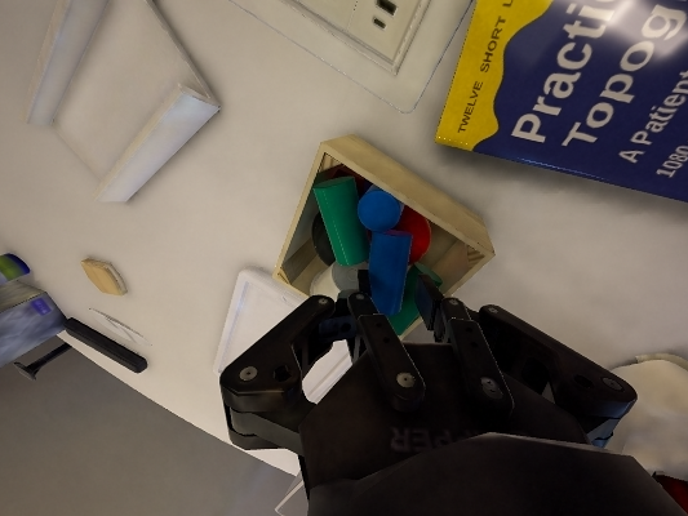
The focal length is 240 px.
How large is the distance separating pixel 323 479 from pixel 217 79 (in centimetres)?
28.2

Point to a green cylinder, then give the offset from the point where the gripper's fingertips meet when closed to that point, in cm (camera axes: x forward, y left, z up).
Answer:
(354, 239), offset (0.3, 2.6, 3.1)

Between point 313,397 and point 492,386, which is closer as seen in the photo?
point 492,386

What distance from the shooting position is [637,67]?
0.099 meters

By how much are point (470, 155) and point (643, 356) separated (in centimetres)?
25.6

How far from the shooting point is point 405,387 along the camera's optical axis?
6.7cm

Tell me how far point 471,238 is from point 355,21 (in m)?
0.166

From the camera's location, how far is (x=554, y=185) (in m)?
0.166

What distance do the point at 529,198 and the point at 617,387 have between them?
5.85 inches

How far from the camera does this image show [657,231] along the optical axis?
15.6 cm

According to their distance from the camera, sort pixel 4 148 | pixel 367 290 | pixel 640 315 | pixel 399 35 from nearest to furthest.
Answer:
pixel 367 290, pixel 399 35, pixel 640 315, pixel 4 148

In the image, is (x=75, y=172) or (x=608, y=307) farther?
(x=75, y=172)

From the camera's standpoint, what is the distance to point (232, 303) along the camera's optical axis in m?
0.370

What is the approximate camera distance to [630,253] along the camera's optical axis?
16.8 centimetres

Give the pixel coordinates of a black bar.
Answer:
(123,359)

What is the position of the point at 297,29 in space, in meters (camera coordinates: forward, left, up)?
(0.177, 0.030, 0.163)

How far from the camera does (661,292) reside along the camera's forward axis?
0.567ft

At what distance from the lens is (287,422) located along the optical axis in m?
0.072

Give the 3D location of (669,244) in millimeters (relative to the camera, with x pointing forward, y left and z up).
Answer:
(156, -244, 10)

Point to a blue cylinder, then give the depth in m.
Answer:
(384,214), 0.160 m
